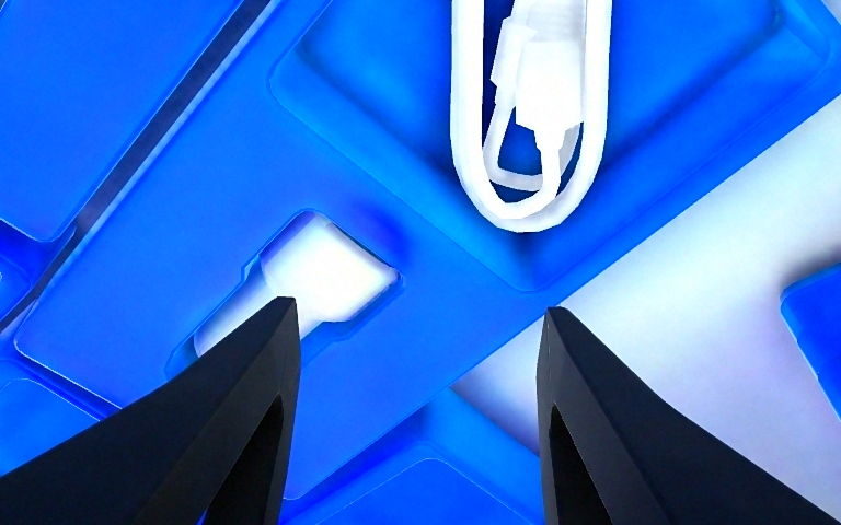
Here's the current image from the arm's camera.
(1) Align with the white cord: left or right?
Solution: Right
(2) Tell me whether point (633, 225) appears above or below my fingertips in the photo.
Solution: Above
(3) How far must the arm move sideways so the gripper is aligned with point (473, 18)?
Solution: 0.008 m to the right
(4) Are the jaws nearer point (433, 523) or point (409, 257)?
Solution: Point (409, 257)
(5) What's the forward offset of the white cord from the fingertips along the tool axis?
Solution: 0.046 m
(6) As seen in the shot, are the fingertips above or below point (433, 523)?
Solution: Above
